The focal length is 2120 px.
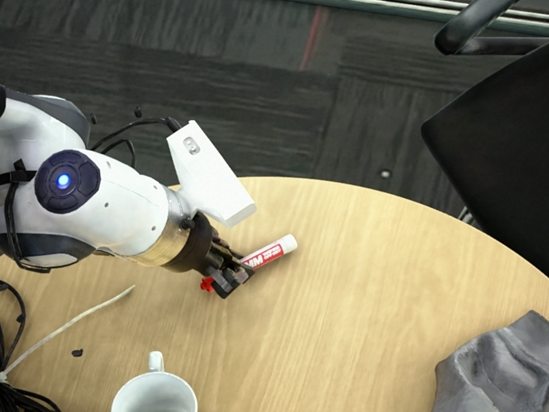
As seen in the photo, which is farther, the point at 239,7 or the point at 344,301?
the point at 239,7

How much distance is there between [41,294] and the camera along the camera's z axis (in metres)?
2.450

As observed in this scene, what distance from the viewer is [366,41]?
3586 millimetres

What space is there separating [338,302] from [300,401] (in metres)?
0.134

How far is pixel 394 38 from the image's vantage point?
11.761 ft

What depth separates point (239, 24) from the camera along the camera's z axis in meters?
3.626

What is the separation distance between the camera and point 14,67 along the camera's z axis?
11.836 ft

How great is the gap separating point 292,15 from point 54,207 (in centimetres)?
154.6

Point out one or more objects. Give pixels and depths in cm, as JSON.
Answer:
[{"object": "grey sweatshirt", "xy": [530, 365], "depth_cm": 231.7}]

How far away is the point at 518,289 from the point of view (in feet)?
7.884

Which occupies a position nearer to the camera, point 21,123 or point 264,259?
point 21,123

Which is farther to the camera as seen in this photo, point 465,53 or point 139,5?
point 139,5

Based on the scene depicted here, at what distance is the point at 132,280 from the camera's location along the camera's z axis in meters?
2.451

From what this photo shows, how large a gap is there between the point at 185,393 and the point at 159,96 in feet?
4.416

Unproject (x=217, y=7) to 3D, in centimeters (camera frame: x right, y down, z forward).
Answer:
(-9.7, -34.1, 365.1)

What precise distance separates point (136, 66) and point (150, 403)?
1.364 m

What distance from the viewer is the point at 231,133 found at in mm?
3496

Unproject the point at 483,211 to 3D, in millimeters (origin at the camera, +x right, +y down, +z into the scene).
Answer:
(273, 8, 2776)
